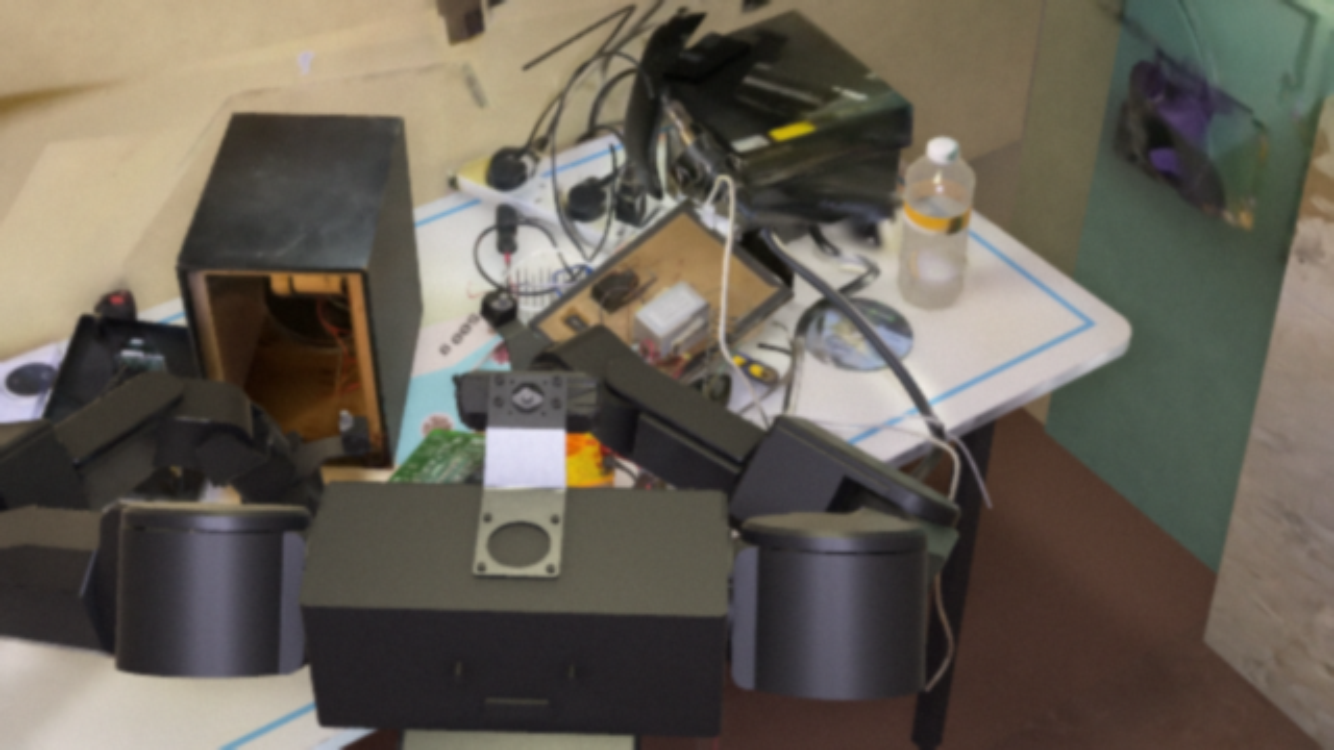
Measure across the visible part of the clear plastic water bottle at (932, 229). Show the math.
True size ≈ 7.2 cm
Endpoints: (902, 227), (968, 233)
Size in pixels = √((968 - 902)² + (233 - 227)²) = 66 px
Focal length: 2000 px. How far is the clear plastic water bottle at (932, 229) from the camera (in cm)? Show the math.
Distance = focal length × true size / size in pixels = 2000 × 7.2 / 66 = 218.2 cm
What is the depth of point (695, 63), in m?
2.339
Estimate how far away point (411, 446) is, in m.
2.069
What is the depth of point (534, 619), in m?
1.209
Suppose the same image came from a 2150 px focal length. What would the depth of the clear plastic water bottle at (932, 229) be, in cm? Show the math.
Distance = focal length × true size / size in pixels = 2150 × 7.2 / 66 = 234.5 cm
